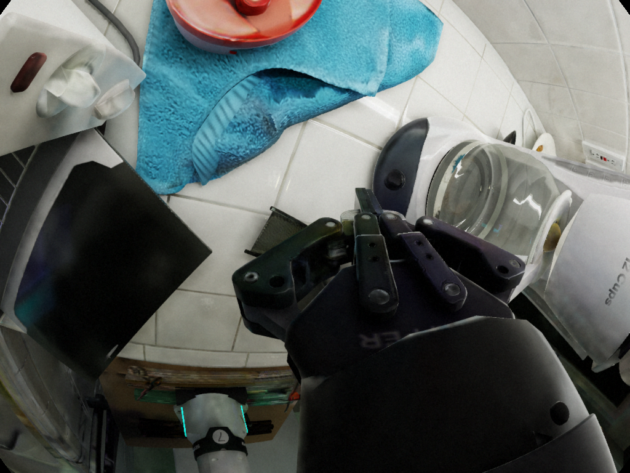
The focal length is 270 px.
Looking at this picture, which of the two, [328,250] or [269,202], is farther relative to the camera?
[269,202]

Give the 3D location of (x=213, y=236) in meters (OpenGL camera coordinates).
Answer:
(-0.108, 0.000, -0.267)

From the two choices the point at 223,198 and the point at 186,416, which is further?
the point at 186,416

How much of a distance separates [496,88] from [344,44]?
12.22 inches

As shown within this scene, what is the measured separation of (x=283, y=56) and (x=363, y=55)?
80 mm

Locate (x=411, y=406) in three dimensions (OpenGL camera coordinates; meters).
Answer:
(0.015, -0.026, -0.033)

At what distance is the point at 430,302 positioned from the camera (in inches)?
3.19

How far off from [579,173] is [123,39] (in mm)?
488

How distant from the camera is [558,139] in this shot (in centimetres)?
41.4

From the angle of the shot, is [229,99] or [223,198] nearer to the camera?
[229,99]

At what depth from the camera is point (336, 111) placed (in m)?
0.258

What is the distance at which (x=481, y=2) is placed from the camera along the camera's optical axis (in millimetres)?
197

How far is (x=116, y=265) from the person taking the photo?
19.9cm

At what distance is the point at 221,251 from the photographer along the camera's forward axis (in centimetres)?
27.8

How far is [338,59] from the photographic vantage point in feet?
0.664

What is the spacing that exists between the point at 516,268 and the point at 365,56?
0.223 m

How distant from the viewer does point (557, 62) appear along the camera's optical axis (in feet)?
0.684

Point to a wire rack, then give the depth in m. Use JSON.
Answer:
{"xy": [32, 154], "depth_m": 0.103}
